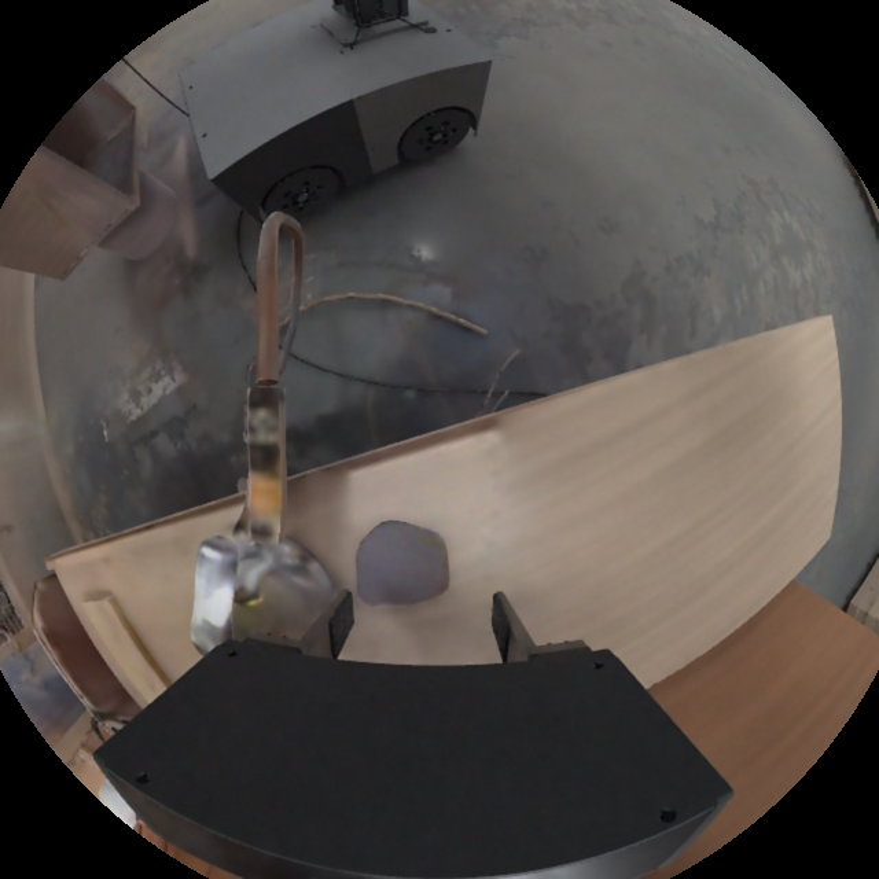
What planar move lines the claw up with the pale wooden board @ (131, 664), no forward motion (centimeters)?
39.2 cm to the left; 18.6 cm down
Would the tool's pointing direction hit within 3 cm of the surface at (364, 633)? Return a boolean.
false
TCP to the surface at (142, 642), side/vertical/depth components (centimeters)?
35.1 cm to the left; 13.9 cm down; 6.0 cm forward
does the surface at (734, 429) fall within 20 cm of gripper tips
Return a boolean.
false
remaining TCP advance to the pale wooden board @ (131, 664) (centimeters)?
5.6 cm
Looking down the gripper's axis, how far ahead of the tips is the surface at (364, 633) (centimeters)?
5.3 cm
